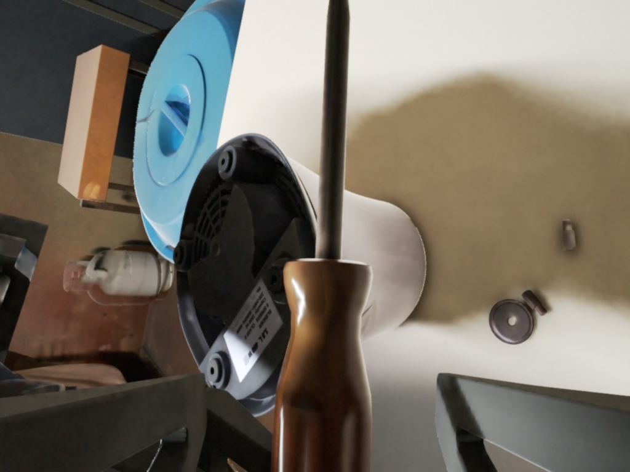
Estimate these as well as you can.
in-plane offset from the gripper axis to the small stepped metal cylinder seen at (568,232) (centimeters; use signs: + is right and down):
16, -2
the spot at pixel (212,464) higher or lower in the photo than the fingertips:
lower
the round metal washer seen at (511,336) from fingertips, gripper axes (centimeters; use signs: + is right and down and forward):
13, 5, 18
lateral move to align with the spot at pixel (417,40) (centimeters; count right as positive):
9
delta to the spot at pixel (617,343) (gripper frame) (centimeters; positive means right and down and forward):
17, 4, 14
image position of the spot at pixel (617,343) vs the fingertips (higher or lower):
higher
